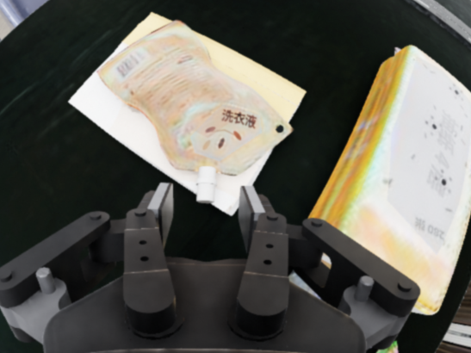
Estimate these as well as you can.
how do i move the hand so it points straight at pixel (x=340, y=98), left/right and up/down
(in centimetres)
right by 15.1; up by 5.3
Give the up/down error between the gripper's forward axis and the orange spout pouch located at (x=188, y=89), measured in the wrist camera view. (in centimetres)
up by 5.9
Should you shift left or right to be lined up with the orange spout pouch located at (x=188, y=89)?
left
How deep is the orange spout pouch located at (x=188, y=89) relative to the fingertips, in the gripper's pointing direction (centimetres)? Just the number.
11.8
